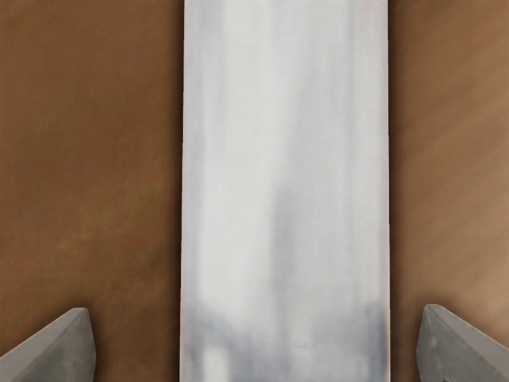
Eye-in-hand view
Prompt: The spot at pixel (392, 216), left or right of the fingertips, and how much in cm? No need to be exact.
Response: 3 right

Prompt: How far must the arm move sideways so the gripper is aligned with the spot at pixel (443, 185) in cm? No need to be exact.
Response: 4 right

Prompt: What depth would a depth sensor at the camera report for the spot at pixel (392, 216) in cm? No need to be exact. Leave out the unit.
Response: 12

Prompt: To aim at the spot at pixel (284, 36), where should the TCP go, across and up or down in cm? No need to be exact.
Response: 1 right / 5 up

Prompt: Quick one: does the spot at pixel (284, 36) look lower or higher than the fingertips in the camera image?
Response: higher

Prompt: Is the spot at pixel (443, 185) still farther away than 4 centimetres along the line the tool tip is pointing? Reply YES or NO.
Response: NO

